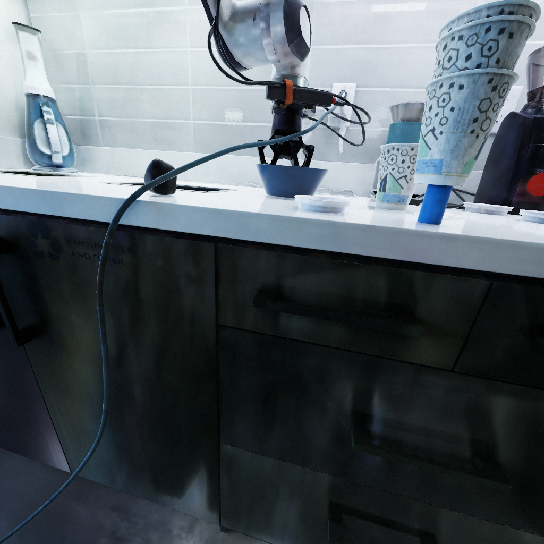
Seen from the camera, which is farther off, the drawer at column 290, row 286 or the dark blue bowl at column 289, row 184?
The dark blue bowl.

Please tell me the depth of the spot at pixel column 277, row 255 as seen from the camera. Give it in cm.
About 34.2 centimeters.

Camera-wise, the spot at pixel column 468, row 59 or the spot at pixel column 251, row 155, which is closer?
The spot at pixel column 468, row 59.

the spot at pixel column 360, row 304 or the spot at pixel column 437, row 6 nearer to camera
The spot at pixel column 360, row 304.

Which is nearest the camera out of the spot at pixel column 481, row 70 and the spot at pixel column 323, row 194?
The spot at pixel column 481, row 70.

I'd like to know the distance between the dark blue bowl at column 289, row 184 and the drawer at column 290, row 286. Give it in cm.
About 28.1 centimeters.

